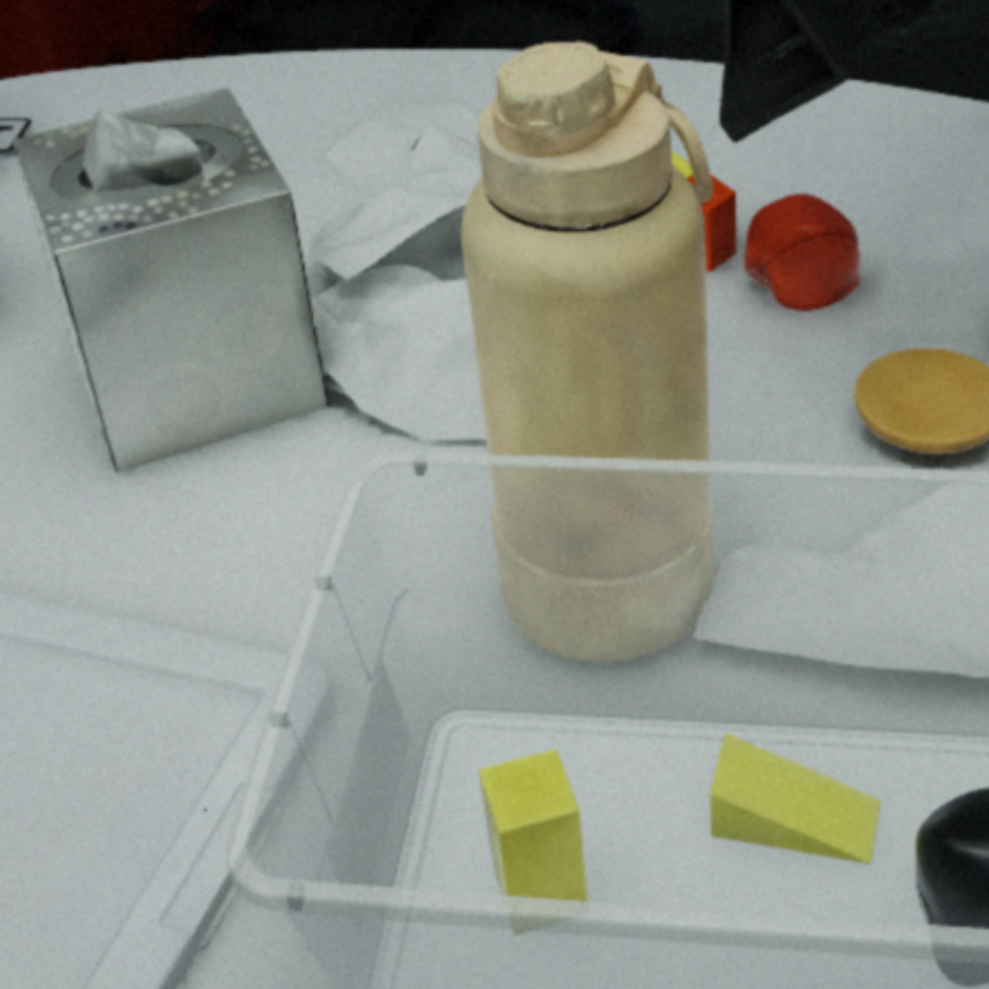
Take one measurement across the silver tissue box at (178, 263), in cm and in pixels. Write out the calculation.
Physical size ~ 16.9 cm
Edge pixels: (134, 109), (229, 437)
Size in pixels = sqrt((229 - 134)**2 + (437 - 109)**2) = 341 px
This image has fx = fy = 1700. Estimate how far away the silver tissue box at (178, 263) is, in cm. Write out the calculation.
Depth = focal length * physical size / size in pixels = 1700 * 16.9 / 341 = 84.3 cm
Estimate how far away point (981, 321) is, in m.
0.89
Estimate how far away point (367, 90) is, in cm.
112.7
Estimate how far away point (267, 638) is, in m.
0.74
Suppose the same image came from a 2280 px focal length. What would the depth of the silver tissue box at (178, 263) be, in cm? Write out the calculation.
Depth = focal length * physical size / size in pixels = 2280 * 16.9 / 341 = 113.0 cm
